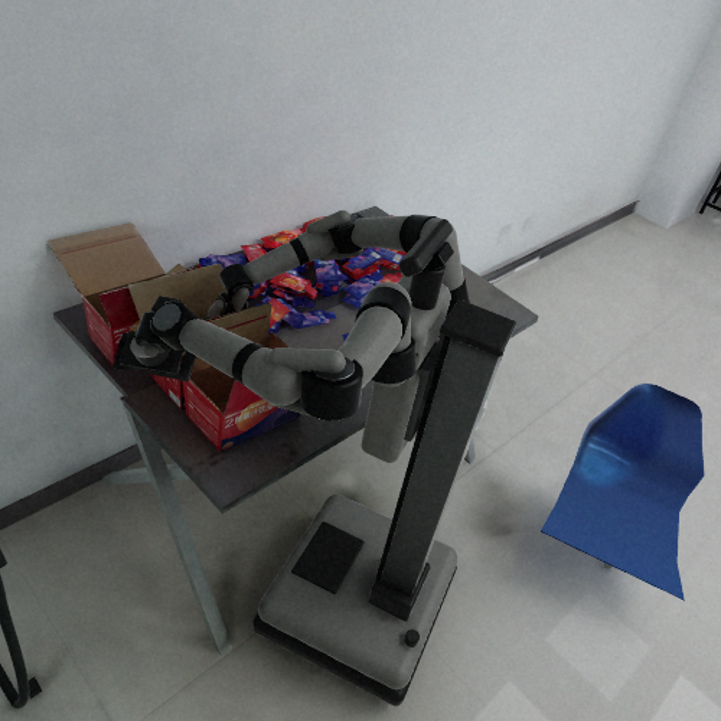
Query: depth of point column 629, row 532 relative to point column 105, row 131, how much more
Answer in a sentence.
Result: Depth-wise, point column 629, row 532 exceeds point column 105, row 131 by 1.6 feet.
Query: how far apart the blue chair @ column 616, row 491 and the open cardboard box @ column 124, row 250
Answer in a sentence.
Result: The direct distance between the blue chair @ column 616, row 491 and the open cardboard box @ column 124, row 250 works out to 5.7 feet.
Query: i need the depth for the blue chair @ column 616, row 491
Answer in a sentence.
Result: Relative to the camera, the blue chair @ column 616, row 491 sits at a depth of 7.2 feet.
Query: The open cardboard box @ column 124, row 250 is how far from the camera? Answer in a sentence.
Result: From where the picture was taken, the open cardboard box @ column 124, row 250 is about 5.8 feet away.
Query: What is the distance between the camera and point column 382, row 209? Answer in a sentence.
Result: The distance from the camera to point column 382, row 209 is 8.3 feet.
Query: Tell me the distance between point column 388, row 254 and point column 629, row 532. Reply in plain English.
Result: Straight-line distance, point column 388, row 254 to point column 629, row 532: 4.0 feet.
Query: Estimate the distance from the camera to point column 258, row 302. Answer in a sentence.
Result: Point column 258, row 302 appears at a camera distance of 6.4 feet.
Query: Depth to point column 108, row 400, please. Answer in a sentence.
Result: The photo places point column 108, row 400 at a depth of 7.1 feet.
